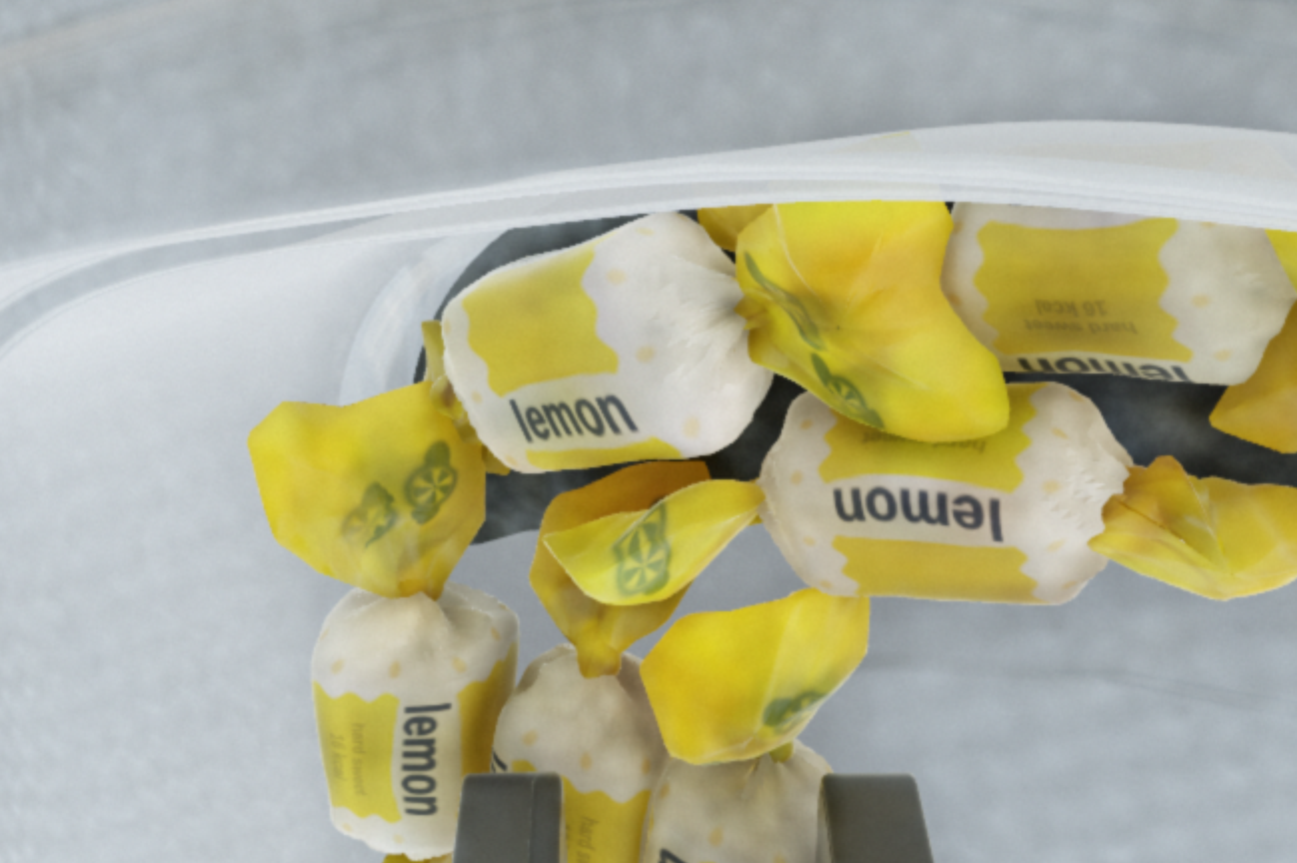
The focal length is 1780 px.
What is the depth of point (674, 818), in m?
0.14
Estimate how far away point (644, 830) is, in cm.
14.0
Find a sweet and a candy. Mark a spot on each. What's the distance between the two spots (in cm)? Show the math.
Sweet: pixel (762, 786), depth: about 13.5 cm
Candy: pixel (594, 364), depth: about 12.0 cm
Offset in the image plane: about 3.4 cm
Depth offset = 13.5 - 12.0 = 1.5 cm
Total distance = sqrt(offset in the image plane^2 + depth offset^2) = sqrt(3.4^2 + 1.5^2) = 3.7 cm
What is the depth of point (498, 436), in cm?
12.9
